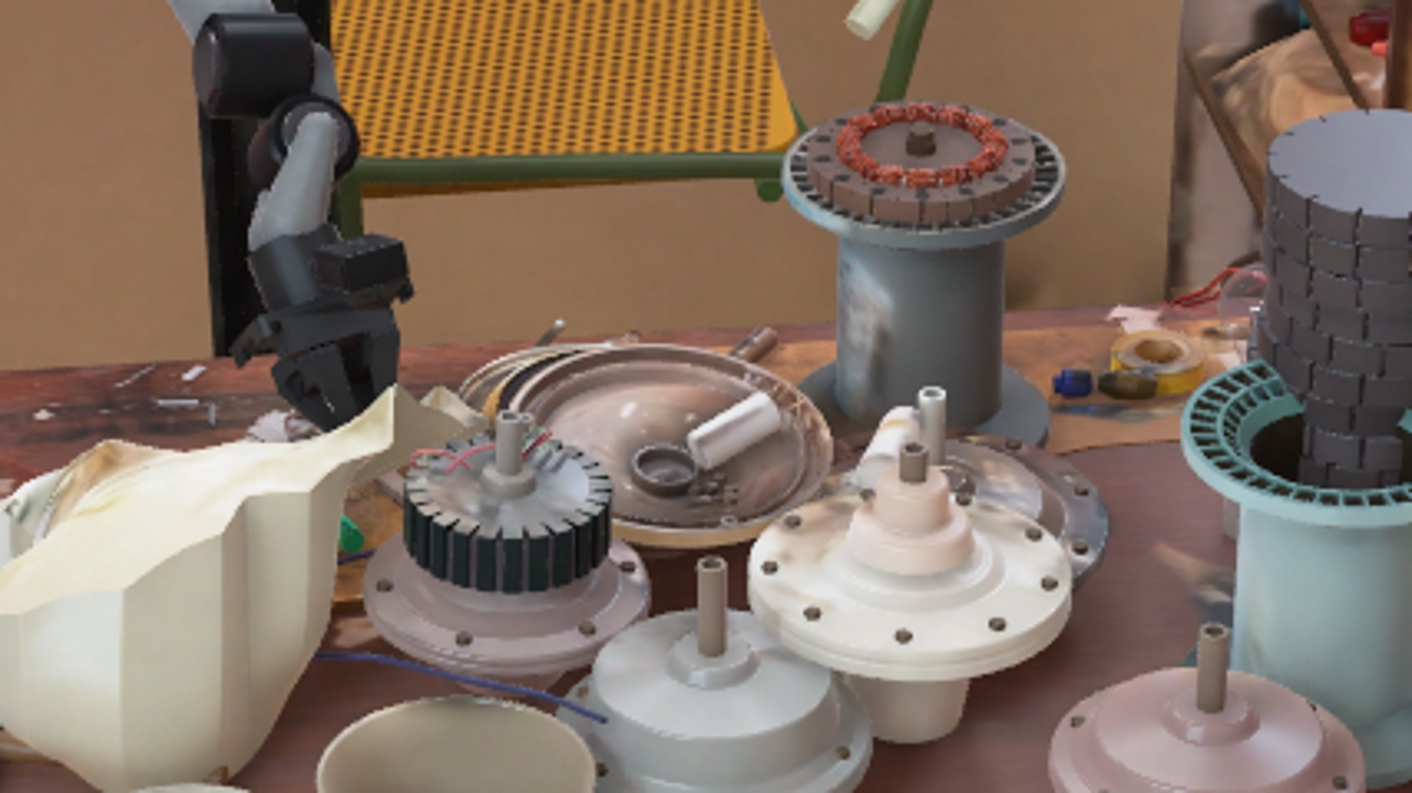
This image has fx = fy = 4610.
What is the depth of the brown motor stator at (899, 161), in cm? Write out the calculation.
True size ≈ 13.0 cm
Opposite edges: (807, 161), (1034, 161)
Size in pixels = 1034 − 807 = 227 px
Distance from the camera = focal length × true size / size in pixels = 4610 × 13.0 / 227 = 264.0 cm
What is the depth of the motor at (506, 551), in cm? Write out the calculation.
True size ≈ 14.5 cm
Opposite edges: (404, 508), (648, 611)
Size in pixels = √((648 − 404)² + (611 − 508)²) = 265 px
Distance from the camera = focal length × true size / size in pixels = 4610 × 14.5 / 265 = 252.2 cm
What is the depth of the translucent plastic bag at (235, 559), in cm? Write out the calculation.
True size ≈ 16.0 cm
Opposite edges: (213, 446), (269, 733)
Size in pixels = √((269 − 213)² + (733 − 446)²) = 292 px
Distance from the camera = focal length × true size / size in pixels = 4610 × 16.0 / 292 = 252.6 cm
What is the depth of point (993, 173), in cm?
263.7
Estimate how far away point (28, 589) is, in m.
2.423
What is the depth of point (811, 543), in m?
2.472
